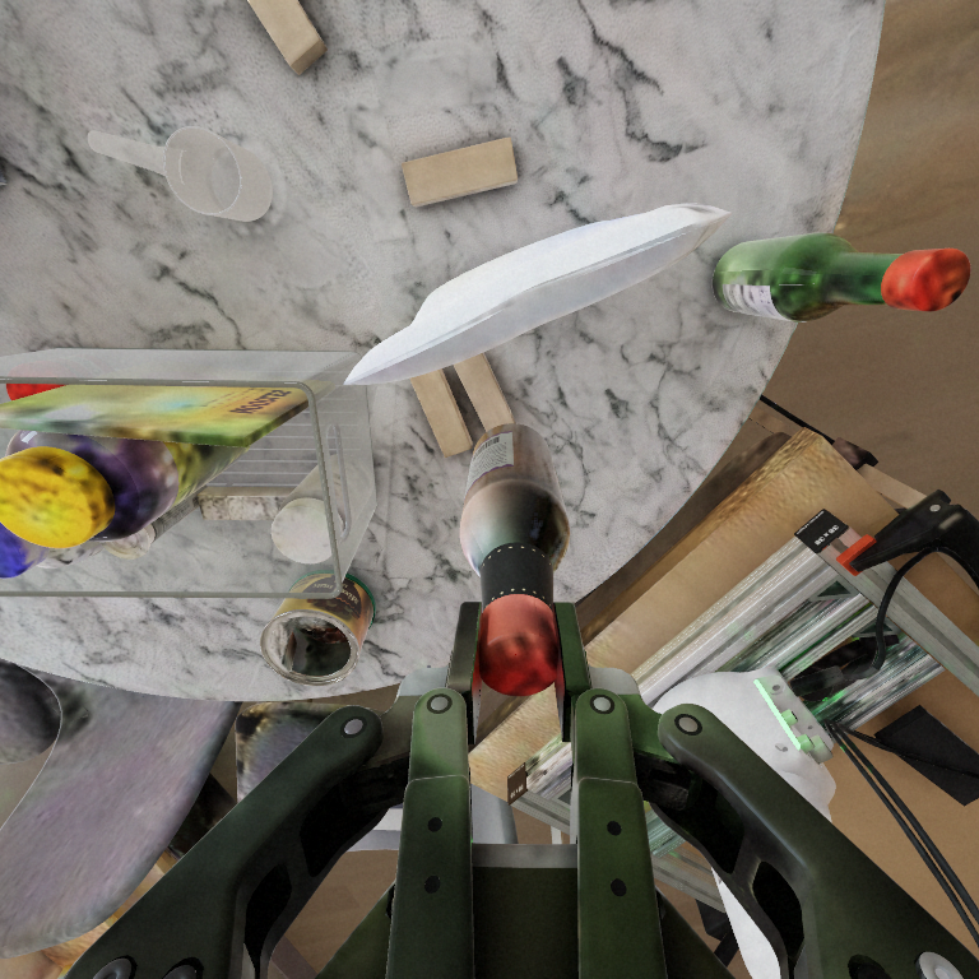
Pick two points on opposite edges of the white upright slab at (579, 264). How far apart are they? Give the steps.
True span ≈ 13.2 cm
Endpoints: (357, 364), (712, 206)
Span in pixels = √((712 − 357)² + (364 − 206)²) = 389 px
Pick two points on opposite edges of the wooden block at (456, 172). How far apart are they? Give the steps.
True span ≈ 7.5 cm
Endpoints: (406, 185), (514, 159)
Span in pixels = √((514 − 406)² + (185 − 159)²) = 111 px
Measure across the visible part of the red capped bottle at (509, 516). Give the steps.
True span ≈ 4.5 cm
Endpoints: (461, 516), (566, 516)
Span in pixels = 566 − 461 = 105 px
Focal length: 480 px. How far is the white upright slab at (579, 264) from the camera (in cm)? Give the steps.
Distance from the camera = focal length × true span ÷ span in pixels = 480 × 13.2 ÷ 389 = 16.3 cm
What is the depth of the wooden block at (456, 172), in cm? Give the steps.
Distance from the camera = focal length × true span ÷ span in pixels = 480 × 7.5 ÷ 111 = 32.4 cm
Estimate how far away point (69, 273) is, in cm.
35.7
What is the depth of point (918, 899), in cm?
78.4
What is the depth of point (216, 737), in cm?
71.7
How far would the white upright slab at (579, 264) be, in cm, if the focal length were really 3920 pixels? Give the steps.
Distance from the camera = focal length × true span ÷ span in pixels = 3920 × 13.2 ÷ 389 = 133.0 cm
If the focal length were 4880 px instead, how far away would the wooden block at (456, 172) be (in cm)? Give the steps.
Distance from the camera = focal length × true span ÷ span in pixels = 4880 × 7.5 ÷ 111 = 329.7 cm
